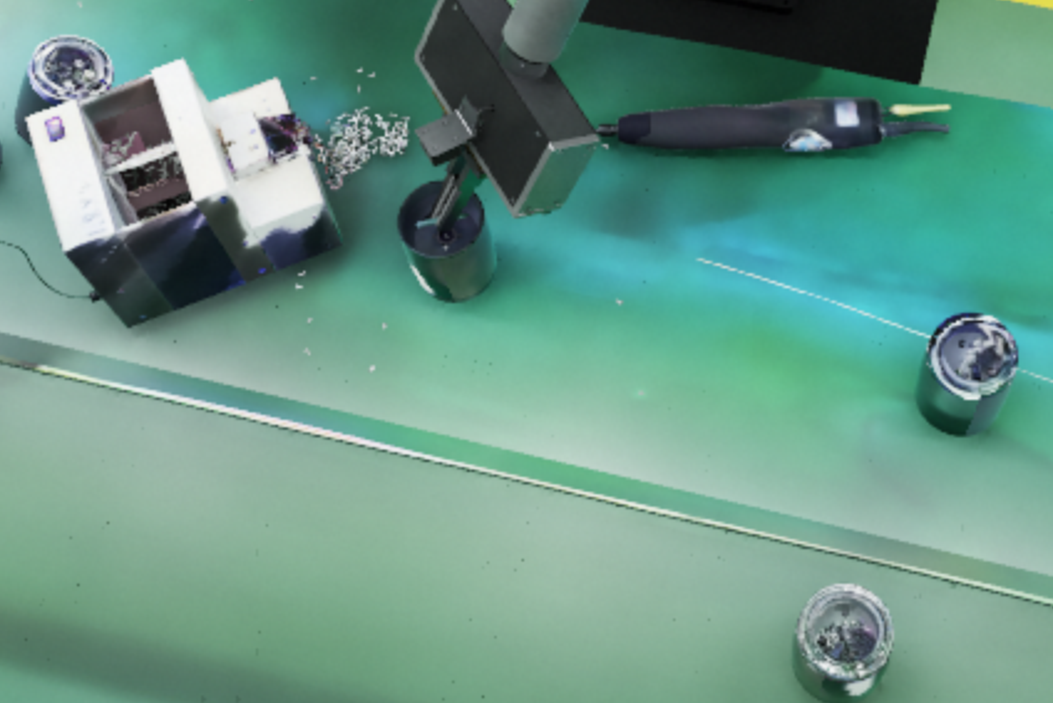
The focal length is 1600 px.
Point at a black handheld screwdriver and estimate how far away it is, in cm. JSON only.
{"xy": [830, 127], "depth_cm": 134.6}
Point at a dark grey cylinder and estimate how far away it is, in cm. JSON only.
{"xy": [828, 664], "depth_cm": 109.4}
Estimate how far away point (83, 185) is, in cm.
121.3
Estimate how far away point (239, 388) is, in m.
1.295
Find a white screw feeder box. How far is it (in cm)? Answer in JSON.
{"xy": [224, 167], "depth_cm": 124.3}
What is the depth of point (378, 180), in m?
1.380
